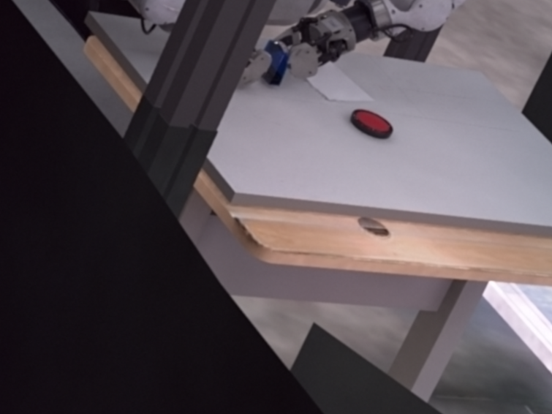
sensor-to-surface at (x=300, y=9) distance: 4.56 m.
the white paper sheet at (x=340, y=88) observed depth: 4.35 m.
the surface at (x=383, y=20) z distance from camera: 4.25 m.
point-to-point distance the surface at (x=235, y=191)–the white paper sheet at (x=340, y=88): 0.54 m.
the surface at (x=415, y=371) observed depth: 4.56 m.
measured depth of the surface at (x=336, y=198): 3.99 m.
